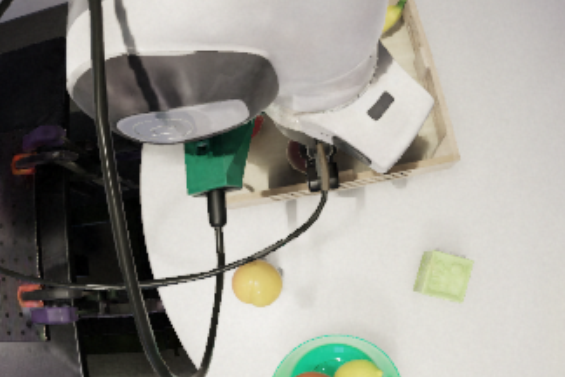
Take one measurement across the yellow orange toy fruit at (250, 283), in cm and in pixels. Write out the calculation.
Physical size ≈ 5.9 cm
Endpoints: (232, 283), (282, 283)
Size in pixels = 282 - 232 = 50 px
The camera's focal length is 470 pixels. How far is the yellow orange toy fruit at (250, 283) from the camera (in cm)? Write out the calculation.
Distance = focal length * physical size / size in pixels = 470 * 5.9 / 50 = 55.5 cm
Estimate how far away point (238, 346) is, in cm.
56.3
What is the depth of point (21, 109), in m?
0.630
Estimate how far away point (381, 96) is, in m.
0.303
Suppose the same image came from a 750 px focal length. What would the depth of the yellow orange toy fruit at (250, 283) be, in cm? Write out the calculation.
Distance = focal length * physical size / size in pixels = 750 * 5.9 / 50 = 88.5 cm
